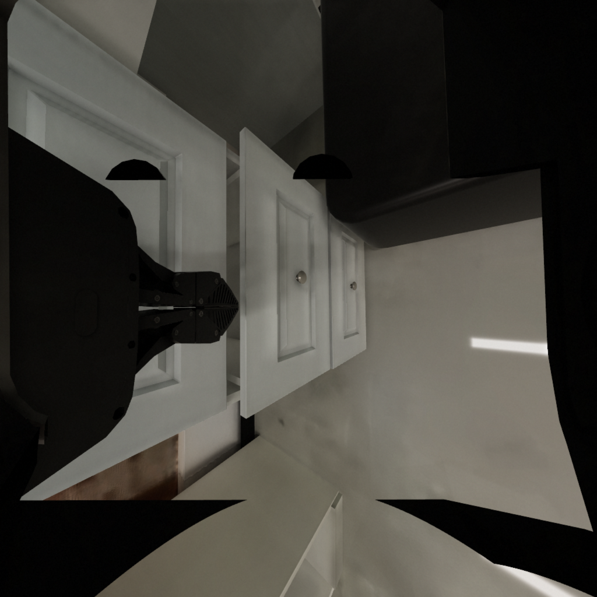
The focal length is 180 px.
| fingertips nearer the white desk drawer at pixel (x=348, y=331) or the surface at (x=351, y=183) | The surface at (x=351, y=183). |
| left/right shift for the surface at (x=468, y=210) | 35.7 cm to the right. |
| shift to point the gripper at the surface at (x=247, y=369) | 1.1 cm to the right / 8.4 cm down. |
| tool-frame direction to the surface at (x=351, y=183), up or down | Up. |
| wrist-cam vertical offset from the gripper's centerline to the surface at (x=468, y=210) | 15.7 cm up. |
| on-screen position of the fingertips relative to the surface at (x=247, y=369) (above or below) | Above. |
